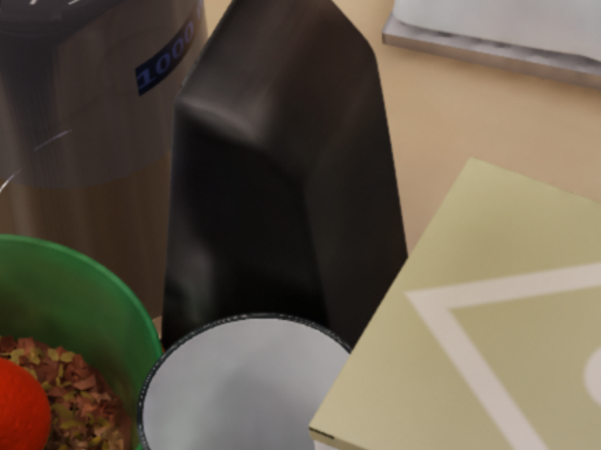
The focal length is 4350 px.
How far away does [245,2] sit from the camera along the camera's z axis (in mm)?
1339

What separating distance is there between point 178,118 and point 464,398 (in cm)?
13.6

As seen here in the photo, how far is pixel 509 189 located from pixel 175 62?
0.13 m

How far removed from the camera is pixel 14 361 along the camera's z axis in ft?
4.68

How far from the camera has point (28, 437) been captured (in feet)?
4.55

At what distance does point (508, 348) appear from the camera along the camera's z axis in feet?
4.16

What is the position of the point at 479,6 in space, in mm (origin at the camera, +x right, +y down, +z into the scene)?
(63, -77, 1519)

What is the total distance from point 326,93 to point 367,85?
0.02m

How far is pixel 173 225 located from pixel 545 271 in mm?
144

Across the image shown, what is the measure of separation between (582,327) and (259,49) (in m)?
0.14

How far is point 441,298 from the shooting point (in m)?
1.28

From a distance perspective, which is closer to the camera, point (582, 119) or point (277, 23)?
point (277, 23)

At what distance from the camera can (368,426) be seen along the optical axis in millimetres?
1255

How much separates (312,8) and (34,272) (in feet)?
0.49

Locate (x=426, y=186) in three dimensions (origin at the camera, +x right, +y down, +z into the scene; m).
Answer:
(0.043, -0.013, 1.500)

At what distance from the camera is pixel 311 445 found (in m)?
1.40

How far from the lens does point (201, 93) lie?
4.325ft

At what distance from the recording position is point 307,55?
133.5 cm

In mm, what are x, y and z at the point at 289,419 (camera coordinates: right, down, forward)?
(-4, 62, 1395)
